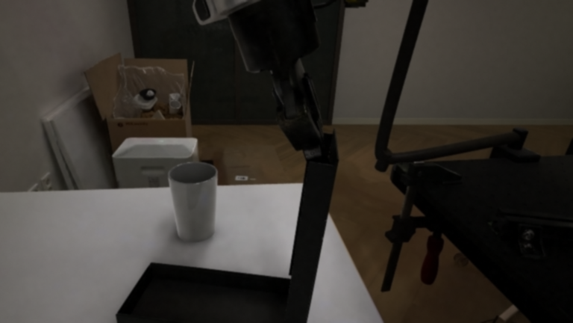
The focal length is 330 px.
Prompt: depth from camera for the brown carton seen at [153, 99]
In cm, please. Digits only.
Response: 204.1

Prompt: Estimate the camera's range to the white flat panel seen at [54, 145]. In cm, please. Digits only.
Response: 156.7

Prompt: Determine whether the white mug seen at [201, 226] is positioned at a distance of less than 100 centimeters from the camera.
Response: Yes

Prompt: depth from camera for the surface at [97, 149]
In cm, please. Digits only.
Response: 189.5

